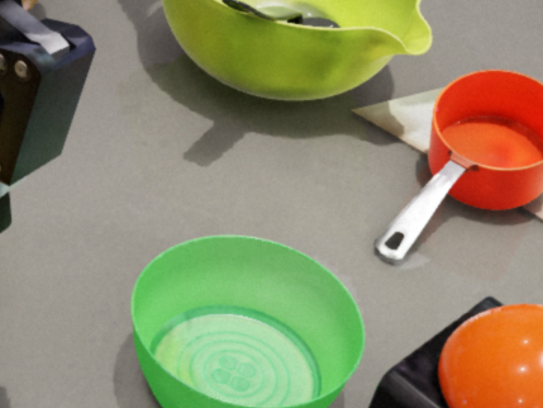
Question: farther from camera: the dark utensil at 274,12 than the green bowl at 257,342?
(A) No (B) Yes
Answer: (B) Yes

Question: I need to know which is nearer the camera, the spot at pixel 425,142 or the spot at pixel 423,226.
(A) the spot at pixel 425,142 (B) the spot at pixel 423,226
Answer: (B) the spot at pixel 423,226

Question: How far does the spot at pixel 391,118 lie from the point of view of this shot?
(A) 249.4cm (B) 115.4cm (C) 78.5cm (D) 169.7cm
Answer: (C) 78.5cm

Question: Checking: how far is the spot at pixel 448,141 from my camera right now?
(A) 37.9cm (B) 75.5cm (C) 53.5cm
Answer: (B) 75.5cm

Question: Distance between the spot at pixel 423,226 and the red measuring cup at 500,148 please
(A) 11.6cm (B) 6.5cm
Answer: (A) 11.6cm

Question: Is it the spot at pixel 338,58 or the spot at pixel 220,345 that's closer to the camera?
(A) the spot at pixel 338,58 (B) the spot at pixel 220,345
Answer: (B) the spot at pixel 220,345

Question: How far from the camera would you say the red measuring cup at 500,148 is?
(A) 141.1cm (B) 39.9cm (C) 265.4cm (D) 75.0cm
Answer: (D) 75.0cm

